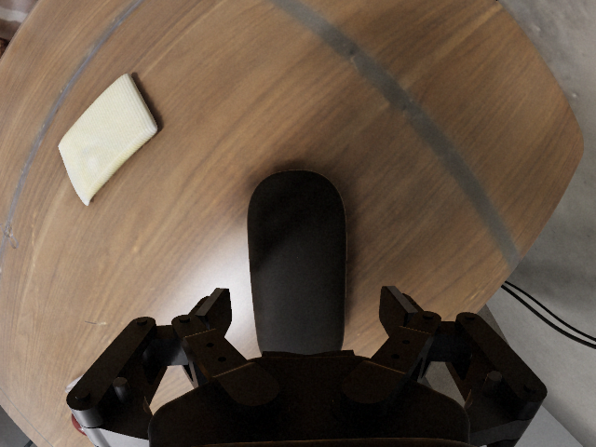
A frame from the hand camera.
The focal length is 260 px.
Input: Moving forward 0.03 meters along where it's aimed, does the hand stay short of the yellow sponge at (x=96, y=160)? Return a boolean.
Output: True
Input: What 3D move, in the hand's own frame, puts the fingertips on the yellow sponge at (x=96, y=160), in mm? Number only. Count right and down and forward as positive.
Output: [-182, -94, 43]
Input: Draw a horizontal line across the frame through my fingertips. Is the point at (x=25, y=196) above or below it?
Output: Above
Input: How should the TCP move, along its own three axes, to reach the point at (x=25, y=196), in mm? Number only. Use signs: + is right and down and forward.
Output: [-340, -69, 57]
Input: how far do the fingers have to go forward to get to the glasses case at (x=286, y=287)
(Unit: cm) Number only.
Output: 2.5
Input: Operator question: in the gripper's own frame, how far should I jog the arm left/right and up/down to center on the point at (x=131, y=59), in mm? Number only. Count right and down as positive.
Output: [-163, -194]
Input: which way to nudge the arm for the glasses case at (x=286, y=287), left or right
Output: left
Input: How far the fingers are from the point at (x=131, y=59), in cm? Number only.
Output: 25.9
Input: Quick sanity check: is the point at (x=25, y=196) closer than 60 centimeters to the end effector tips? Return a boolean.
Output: True
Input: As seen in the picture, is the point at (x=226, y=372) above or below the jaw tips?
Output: Below
